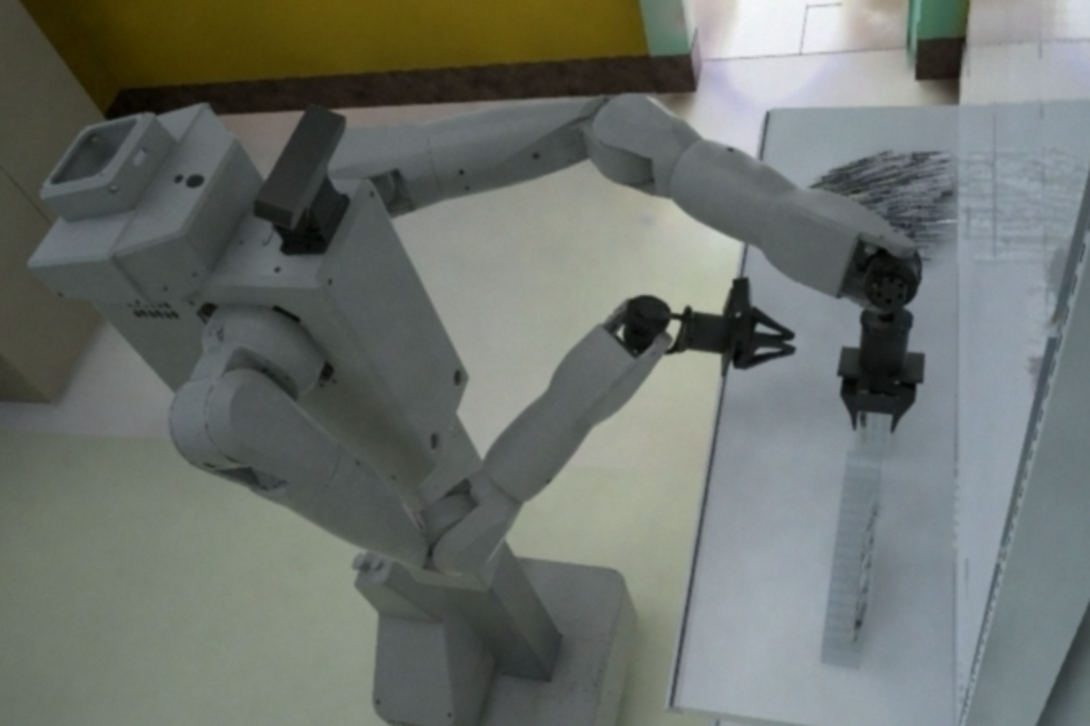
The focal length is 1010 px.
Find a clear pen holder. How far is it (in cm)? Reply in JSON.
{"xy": [842, 653], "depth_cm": 128.2}
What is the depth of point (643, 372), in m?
1.470
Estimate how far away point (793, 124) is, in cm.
191.5
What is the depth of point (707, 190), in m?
1.289
